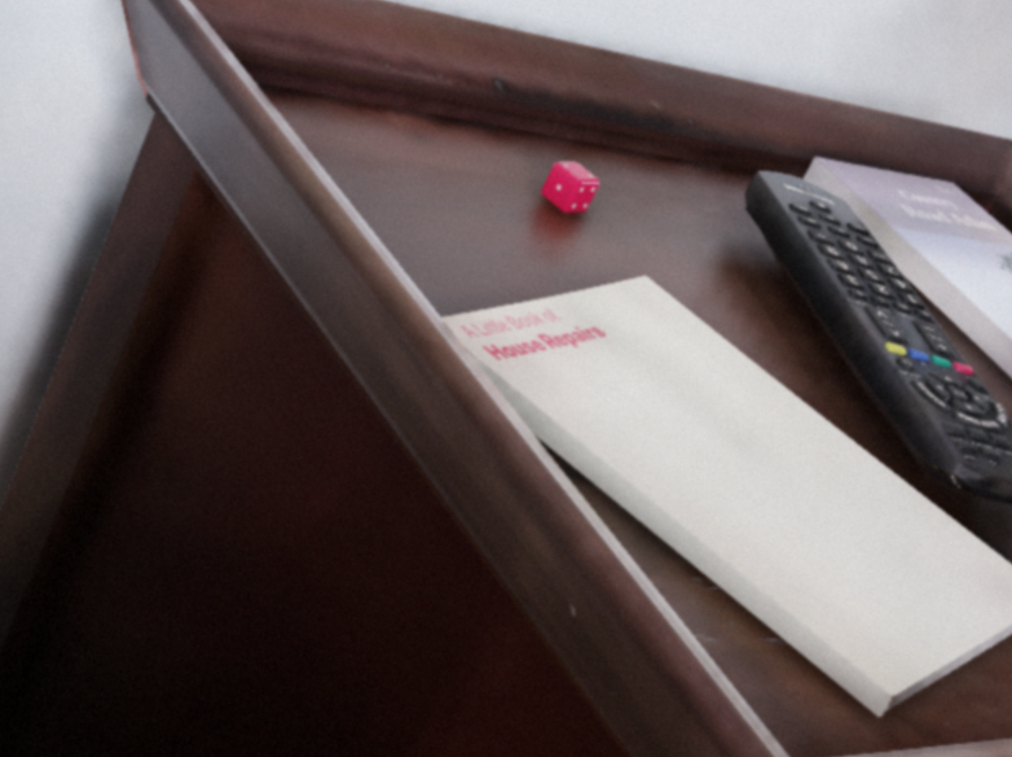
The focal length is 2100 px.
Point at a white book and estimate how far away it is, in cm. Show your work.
Pixel: (740, 485)
Edges: (516, 302), (969, 659)
Apparent span = √((969 − 516)² + (659 − 302)²) = 577 px
Real span ≈ 18.8 cm
Depth = focal length × real span / apparent span = 2100 × 18.8 / 577 = 68.4 cm
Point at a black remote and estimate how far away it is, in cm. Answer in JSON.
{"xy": [905, 341], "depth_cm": 77.6}
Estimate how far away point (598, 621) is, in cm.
54.5
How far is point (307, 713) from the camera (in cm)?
69.1
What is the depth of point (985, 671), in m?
0.648
